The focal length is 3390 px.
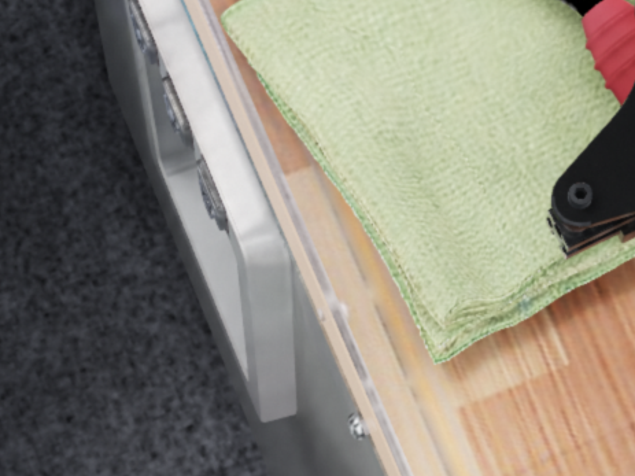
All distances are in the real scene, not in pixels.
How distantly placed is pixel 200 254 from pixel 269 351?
95mm

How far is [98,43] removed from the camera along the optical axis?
54.90 inches

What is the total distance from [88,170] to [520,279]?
59.9 centimetres

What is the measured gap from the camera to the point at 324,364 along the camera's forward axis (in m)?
0.924

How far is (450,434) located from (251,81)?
10.0cm

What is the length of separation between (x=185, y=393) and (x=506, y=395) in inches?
21.89

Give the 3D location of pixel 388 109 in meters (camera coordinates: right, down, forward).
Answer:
(0.017, -0.031, 0.816)

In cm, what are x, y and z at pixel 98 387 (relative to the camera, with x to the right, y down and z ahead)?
(-8.8, 6.0, 135.2)

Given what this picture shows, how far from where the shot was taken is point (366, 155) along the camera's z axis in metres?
0.812

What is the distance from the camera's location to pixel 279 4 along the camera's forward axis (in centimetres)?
82.2

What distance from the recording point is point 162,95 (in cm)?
102.8

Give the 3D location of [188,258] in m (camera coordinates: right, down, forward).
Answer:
(-0.049, 0.008, 1.296)

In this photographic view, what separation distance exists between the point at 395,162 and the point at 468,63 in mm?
31

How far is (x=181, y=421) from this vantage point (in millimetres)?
1348

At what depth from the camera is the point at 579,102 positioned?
815 mm

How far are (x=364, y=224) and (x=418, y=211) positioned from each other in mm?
15

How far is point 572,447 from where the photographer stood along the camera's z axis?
801 millimetres

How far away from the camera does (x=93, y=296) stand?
1363mm
